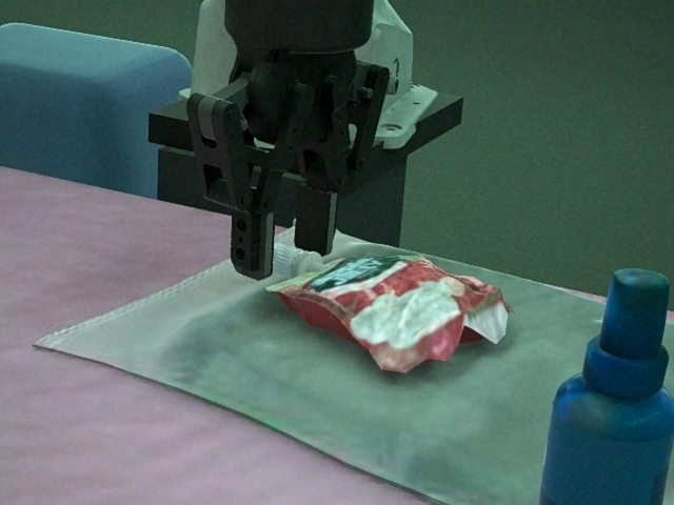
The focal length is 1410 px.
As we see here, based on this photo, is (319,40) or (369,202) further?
(369,202)

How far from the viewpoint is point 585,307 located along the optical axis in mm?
763

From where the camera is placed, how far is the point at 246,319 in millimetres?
721

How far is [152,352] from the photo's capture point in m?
0.70

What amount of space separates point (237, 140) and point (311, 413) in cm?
14.1

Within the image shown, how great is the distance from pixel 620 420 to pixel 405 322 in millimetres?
240

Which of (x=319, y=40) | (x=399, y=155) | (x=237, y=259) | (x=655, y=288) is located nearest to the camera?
(x=655, y=288)

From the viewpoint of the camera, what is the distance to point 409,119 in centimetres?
106.1

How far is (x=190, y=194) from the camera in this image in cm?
103.6

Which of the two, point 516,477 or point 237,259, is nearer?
point 516,477

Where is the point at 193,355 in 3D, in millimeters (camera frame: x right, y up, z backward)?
(-69, -50, -682)

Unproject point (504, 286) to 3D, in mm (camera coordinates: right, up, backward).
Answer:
(93, -19, -782)

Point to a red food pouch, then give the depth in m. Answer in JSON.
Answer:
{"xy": [431, 310], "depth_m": 0.686}

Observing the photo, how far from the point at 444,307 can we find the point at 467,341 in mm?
28

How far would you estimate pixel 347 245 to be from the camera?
850 mm

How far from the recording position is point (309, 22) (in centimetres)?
68.0

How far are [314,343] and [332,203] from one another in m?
0.10

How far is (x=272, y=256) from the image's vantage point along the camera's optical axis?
737 millimetres
